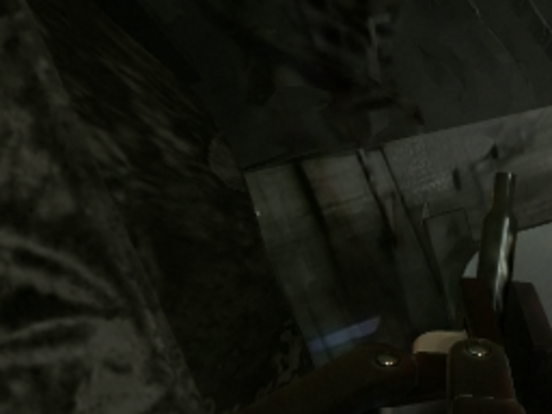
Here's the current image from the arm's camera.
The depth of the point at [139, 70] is 35.7 centimeters.
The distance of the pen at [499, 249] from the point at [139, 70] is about 24.7 centimeters.
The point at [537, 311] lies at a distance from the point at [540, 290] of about 6.2 centimeters.
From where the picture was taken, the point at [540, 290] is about 19.5 centimeters away.
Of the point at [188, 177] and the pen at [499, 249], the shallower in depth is the pen at [499, 249].
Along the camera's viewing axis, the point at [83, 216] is 22.6 centimeters out.
